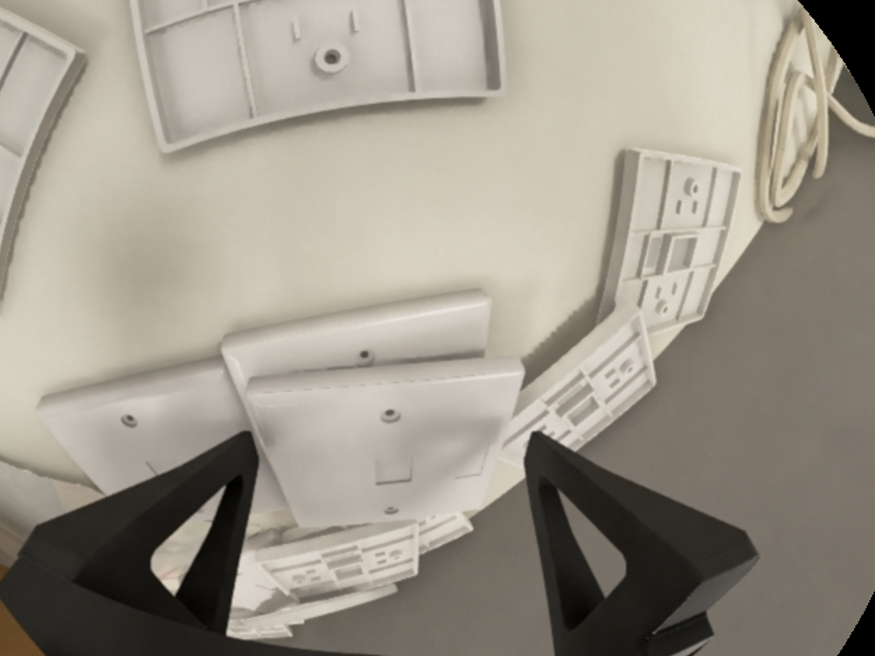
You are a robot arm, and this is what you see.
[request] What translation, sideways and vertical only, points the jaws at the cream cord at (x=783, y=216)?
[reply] right by 9.7 inches / up by 3.9 inches
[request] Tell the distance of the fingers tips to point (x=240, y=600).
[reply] 7.9 inches
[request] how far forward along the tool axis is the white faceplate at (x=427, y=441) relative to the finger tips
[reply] 0.4 inches
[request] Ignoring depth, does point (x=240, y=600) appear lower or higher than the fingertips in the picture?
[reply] lower
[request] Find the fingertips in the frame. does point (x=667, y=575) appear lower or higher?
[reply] lower
